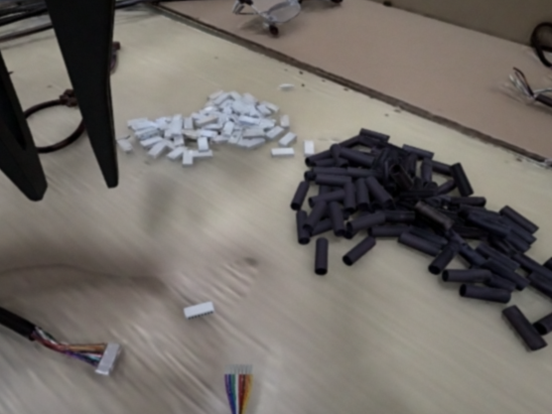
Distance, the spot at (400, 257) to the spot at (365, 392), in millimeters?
79 mm
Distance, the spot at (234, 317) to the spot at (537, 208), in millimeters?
196 mm
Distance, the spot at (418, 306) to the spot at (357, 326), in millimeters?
33 mm
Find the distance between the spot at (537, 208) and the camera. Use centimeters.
23 cm
